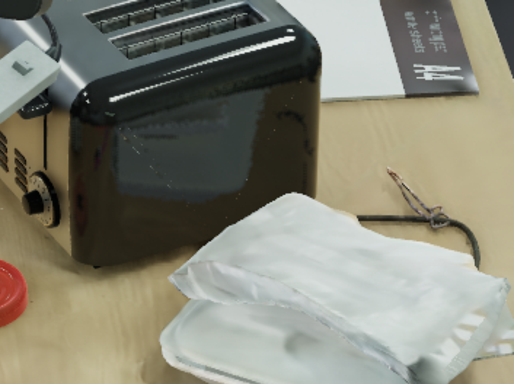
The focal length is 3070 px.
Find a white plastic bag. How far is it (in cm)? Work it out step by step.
Position in the image: (323, 275)
Edges: (221, 232), (486, 340)
Apparent size = sqrt((486 - 221)**2 + (340 - 232)**2) = 286 px
Physical size ~ 24.5 cm
Distance = focal length * physical size / apparent size = 3070 * 24.5 / 286 = 263.0 cm
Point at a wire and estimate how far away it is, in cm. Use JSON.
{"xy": [430, 210], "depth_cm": 273.3}
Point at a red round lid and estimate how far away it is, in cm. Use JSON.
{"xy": [2, 298], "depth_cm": 262.9}
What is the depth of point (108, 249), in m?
2.654
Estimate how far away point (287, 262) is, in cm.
251.2
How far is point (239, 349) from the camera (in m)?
2.505
